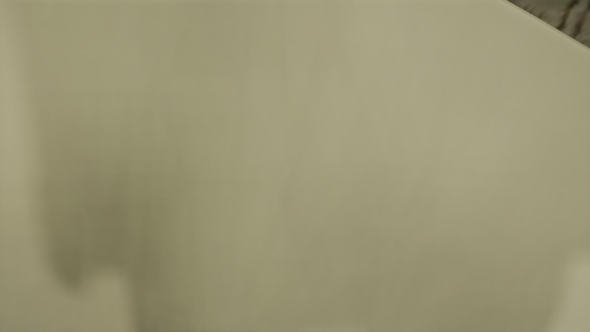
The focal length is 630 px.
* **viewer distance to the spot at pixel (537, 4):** 27.0 inches
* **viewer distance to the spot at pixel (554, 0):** 27.0 inches
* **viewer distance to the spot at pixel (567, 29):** 27.4 inches
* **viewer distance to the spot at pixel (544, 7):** 27.1 inches
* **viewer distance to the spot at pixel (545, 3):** 27.0 inches
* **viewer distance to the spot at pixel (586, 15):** 27.2 inches
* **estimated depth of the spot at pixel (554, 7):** 27.1 inches
